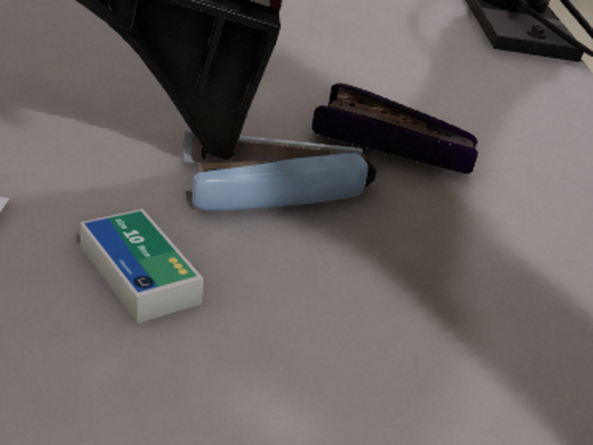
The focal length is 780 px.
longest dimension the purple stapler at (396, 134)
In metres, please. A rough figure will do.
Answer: Physically, the purple stapler at (396, 134) is about 0.09 m in length.
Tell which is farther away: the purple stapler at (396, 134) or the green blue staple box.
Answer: Between the purple stapler at (396, 134) and the green blue staple box, the one lying at greater depth is the purple stapler.
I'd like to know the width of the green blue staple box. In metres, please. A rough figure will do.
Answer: Side to side, the width of the green blue staple box is about 0.03 m.
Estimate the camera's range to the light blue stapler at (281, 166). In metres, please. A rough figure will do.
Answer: Looking through the camera, the light blue stapler at (281, 166) is about 0.37 m away.
